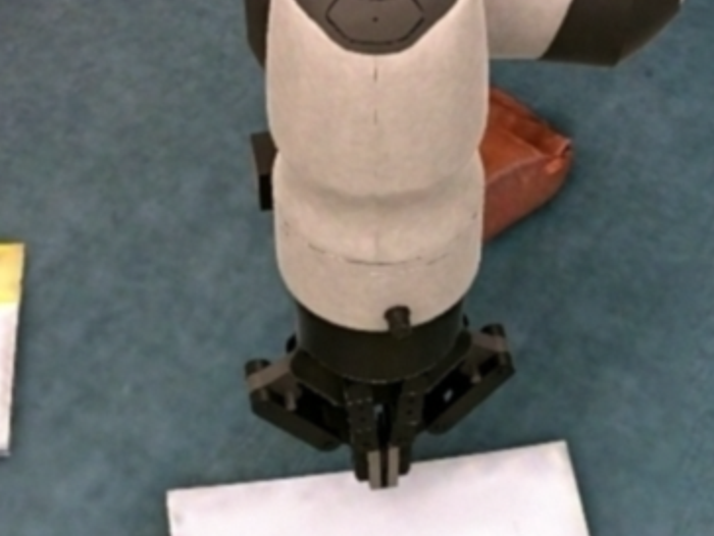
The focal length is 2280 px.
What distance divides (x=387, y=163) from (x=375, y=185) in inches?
0.53

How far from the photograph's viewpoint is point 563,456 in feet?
3.83

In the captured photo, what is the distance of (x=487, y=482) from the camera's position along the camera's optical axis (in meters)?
1.16

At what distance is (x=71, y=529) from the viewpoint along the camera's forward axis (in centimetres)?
115.3

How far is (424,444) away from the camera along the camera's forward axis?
46.60 inches

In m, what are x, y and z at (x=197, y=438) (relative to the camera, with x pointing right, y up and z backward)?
(-0.083, -0.089, -1.187)

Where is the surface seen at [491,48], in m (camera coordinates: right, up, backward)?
(0.056, 0.091, -0.947)

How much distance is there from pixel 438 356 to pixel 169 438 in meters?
0.23

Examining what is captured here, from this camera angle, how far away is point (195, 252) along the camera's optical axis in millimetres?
1265

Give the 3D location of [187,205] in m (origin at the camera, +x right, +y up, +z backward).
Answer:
(-0.096, 0.035, -1.286)

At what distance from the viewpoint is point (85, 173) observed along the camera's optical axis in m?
1.30

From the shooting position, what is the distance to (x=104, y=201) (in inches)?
50.73

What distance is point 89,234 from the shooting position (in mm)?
1274

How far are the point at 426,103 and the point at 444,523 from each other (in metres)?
0.35

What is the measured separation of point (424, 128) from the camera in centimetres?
86.5

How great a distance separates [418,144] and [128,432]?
37.5 centimetres

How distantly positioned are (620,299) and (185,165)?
261mm

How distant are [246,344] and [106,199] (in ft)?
0.43
